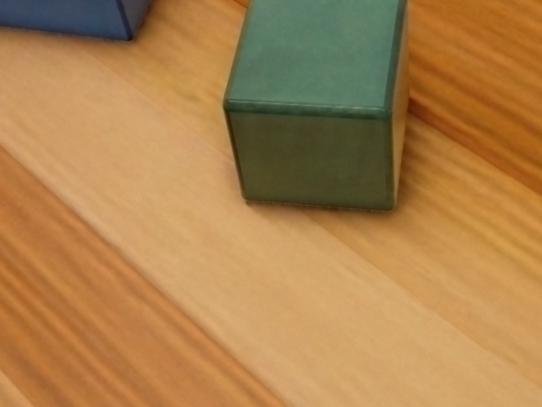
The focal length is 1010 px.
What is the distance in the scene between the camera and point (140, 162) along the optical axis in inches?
8.11

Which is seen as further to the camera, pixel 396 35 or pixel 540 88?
pixel 540 88

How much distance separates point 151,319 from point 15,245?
3.4 centimetres

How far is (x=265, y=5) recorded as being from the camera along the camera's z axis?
186 mm

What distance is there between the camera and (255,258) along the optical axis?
7.47 inches

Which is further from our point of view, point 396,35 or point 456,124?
point 456,124

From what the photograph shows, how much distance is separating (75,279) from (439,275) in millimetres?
68

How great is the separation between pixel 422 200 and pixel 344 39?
0.116 feet

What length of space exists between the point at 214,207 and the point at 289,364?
3.7 centimetres

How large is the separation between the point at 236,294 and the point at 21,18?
0.089m

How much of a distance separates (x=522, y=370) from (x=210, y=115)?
0.081 m

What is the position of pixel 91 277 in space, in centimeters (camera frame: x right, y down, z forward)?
(-3.4, 1.4, 19.1)

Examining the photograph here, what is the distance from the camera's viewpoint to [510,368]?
0.565 feet

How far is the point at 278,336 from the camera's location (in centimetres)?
18.0

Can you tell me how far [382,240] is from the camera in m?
0.189

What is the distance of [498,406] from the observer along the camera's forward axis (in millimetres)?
169

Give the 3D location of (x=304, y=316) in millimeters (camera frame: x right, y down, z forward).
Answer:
(6, 20, 182)

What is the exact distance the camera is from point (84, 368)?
18.1 centimetres

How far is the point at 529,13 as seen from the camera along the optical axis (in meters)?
0.217

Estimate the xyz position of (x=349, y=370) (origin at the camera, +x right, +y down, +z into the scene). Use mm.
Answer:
(13, 28, 175)
